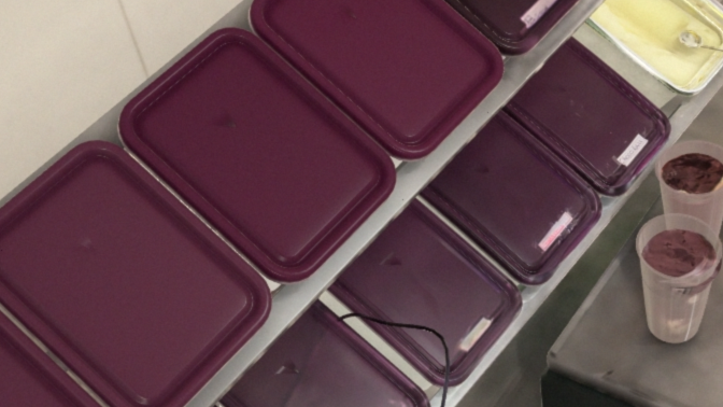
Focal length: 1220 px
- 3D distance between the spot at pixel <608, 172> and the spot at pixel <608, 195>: 2.5 cm
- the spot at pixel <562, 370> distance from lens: 121.7 cm
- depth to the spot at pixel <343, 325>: 110.6 cm
